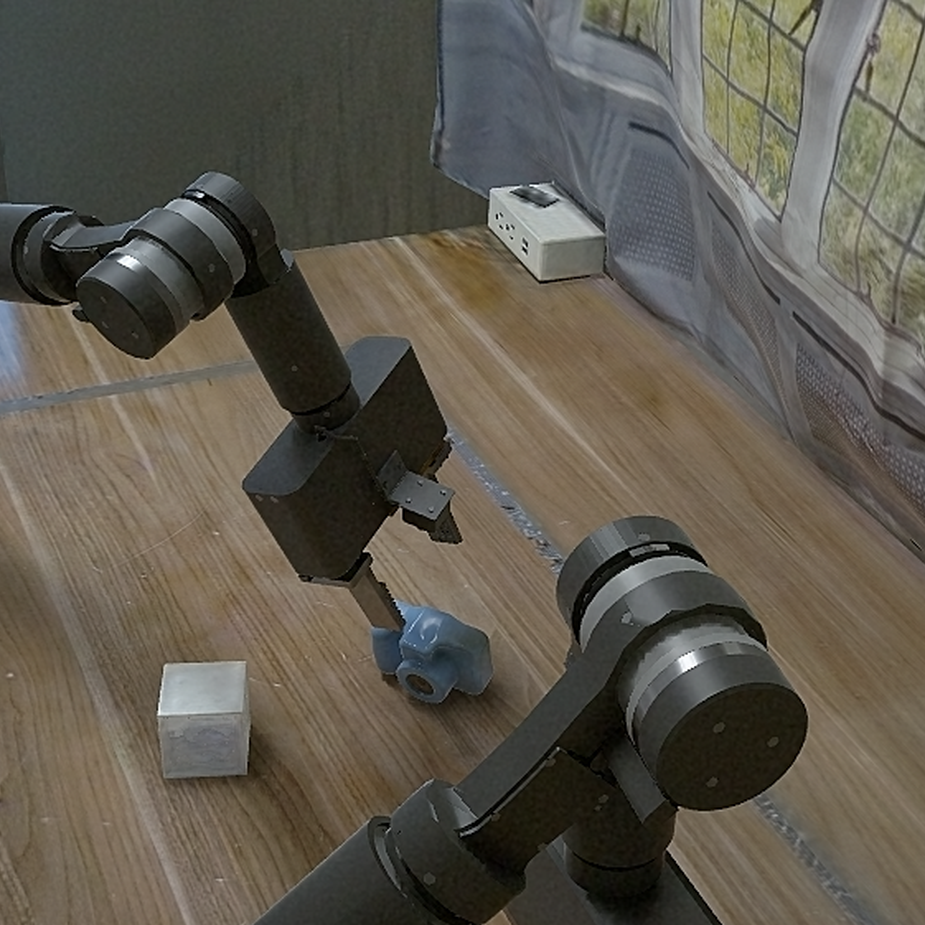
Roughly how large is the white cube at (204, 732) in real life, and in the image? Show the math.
True size ≈ 7.2 cm
Edges: (202, 663), (206, 776)
Size in the image = sqrt((206 - 202)^2 + (776 - 663)^2) = 113 px
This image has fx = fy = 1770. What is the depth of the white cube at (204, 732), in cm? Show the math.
Depth = focal length * true size / size in the image = 1770 * 7.2 / 113 = 112.8 cm
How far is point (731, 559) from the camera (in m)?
1.385
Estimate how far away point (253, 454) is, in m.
1.462
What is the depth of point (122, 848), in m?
1.073
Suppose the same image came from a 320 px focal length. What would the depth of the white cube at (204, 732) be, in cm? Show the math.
Depth = focal length * true size / size in the image = 320 * 7.2 / 113 = 20.4 cm
